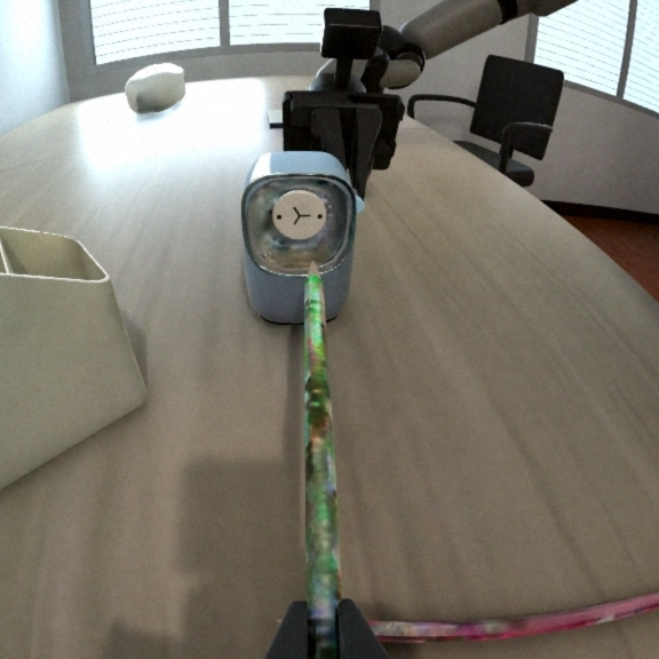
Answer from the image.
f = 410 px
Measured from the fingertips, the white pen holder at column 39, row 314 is 5 in away.
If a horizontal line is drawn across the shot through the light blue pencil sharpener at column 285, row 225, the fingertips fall below it.
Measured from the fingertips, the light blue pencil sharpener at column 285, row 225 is 7 in away.
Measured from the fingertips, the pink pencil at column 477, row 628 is 3 in away.
